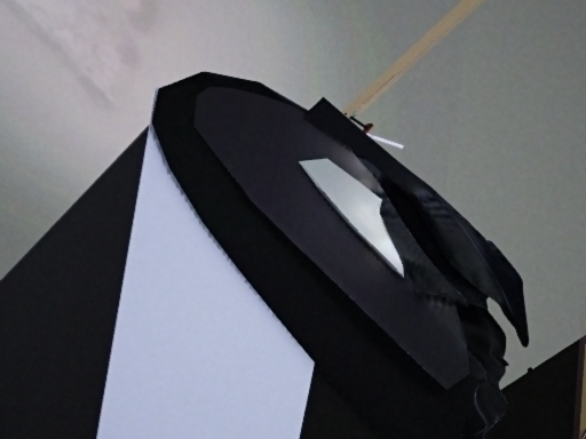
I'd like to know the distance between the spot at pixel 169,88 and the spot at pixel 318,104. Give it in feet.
roughly 0.6 feet
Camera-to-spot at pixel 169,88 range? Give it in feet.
roughly 5.8 feet
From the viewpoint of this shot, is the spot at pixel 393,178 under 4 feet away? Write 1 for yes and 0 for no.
0
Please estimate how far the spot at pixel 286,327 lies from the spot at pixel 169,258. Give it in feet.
roughly 0.5 feet
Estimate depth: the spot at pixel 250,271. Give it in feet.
roughly 5.6 feet
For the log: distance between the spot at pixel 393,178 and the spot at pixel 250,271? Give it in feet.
roughly 0.8 feet
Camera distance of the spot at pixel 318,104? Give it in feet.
roughly 6.1 feet
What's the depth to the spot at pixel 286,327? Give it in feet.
roughly 5.6 feet
